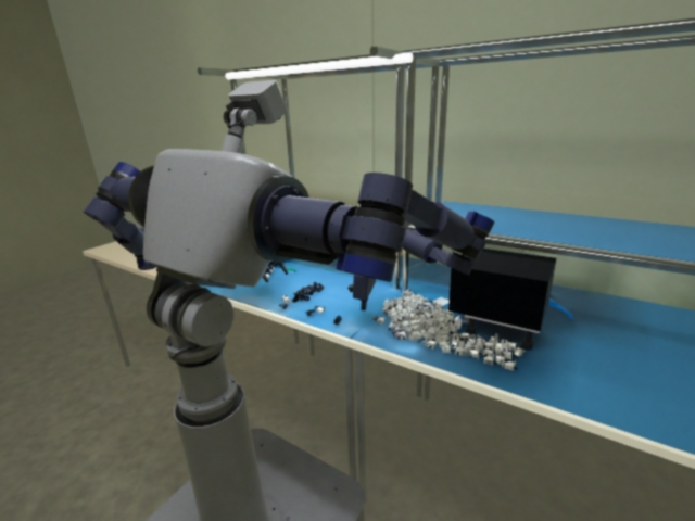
- measured depth of the surface at (337, 472): 127.5 cm.
- farther from camera (the surface at (412, 208) vs the surface at (339, 512)): The surface at (339, 512).
- the surface at (214, 417)-the black equipment located at (516, 304) closer to camera: The surface at (214, 417).
- camera-to-surface at (220, 472) distance: 89.5 cm.
